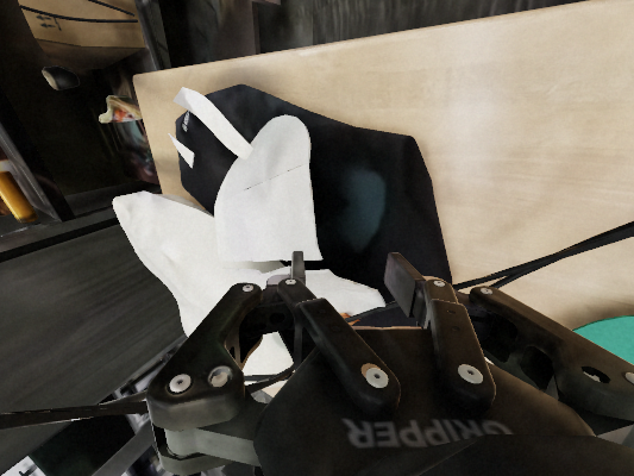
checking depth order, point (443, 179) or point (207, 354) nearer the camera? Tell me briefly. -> Point (207, 354), it seems.
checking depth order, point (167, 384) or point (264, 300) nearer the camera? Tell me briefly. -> Point (167, 384), it seems.
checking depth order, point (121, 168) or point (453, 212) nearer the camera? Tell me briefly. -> Point (453, 212), it seems.
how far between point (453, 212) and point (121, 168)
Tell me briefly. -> 47.7 in or so.
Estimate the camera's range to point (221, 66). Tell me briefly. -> About 11.7 in.
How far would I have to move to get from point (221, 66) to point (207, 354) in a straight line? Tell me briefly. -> The distance is about 13.0 in.
